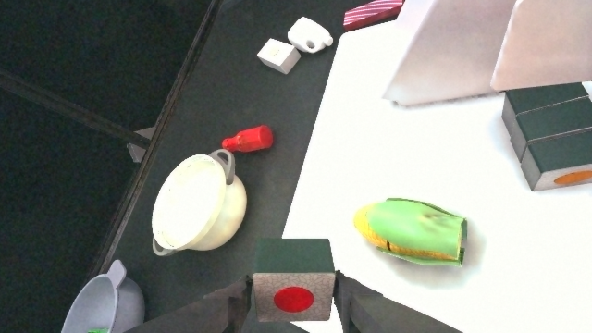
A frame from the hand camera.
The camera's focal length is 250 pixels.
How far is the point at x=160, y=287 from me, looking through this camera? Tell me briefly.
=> About 351 millimeters from the camera.
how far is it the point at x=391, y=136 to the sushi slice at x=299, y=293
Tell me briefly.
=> That's roughly 189 millimeters.
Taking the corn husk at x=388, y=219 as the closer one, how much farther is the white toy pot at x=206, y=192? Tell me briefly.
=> That's about 191 millimeters.
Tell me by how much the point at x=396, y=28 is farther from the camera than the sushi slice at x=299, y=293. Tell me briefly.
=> 123 millimeters farther.
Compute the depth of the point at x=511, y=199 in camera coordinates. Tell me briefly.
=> 186 millimeters, roughly.
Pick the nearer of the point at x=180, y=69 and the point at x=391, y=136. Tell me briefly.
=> Closer: the point at x=391, y=136
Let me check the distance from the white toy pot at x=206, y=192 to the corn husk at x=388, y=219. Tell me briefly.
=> I'd say 275 millimeters.
